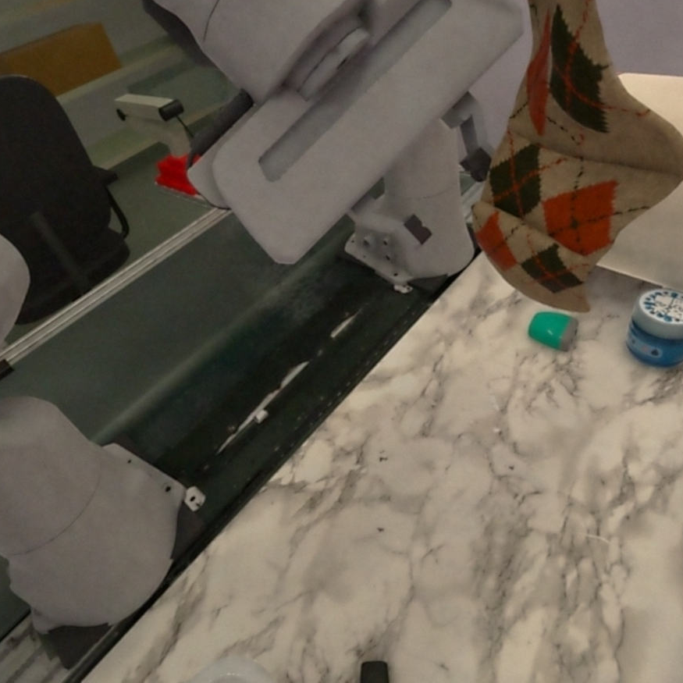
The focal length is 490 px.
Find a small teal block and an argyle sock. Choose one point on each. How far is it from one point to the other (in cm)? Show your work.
Small teal block: pixel (548, 325), depth ≈ 62.2 cm
Argyle sock: pixel (575, 101), depth ≈ 19.9 cm
Gap in the image plane ≈ 22.7 cm
Depth gap = 62.2 - 19.9 = 42.3 cm
Total distance = √(gap in the image plane² + depth gap²) = √(22.7² + 42.3²) = 48.0 cm
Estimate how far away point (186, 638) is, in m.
0.464
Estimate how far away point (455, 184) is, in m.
0.705
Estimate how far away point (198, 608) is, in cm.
48.2
